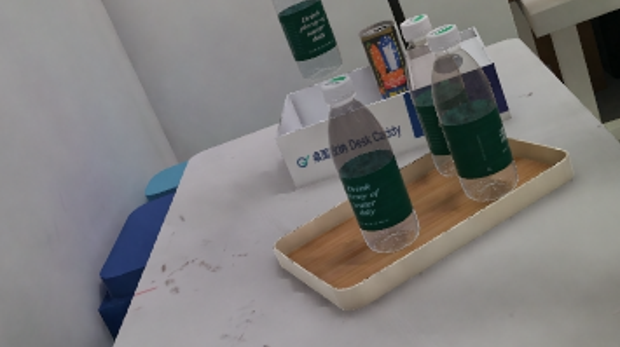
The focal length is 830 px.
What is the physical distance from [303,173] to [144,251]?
305 millimetres

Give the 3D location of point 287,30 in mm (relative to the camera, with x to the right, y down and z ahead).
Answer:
(-30, -185, 1087)

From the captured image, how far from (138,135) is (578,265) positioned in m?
1.140

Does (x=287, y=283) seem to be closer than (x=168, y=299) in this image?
Yes

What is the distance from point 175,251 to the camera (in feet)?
3.644

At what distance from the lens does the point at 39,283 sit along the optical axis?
1103mm

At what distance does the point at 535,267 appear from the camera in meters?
0.762

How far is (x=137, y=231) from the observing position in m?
1.371

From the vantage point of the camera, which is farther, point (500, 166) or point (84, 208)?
point (84, 208)

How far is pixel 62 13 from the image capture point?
1.522m

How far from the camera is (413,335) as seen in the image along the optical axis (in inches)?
28.90

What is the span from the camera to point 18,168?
1157 millimetres

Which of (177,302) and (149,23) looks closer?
(177,302)

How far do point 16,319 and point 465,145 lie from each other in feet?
1.921

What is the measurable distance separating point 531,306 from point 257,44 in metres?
1.201

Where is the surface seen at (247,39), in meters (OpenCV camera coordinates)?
(-0.136, -0.290, 1.801)

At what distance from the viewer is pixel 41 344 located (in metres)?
1.053

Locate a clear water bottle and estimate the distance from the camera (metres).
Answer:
(454,75), 0.849 metres
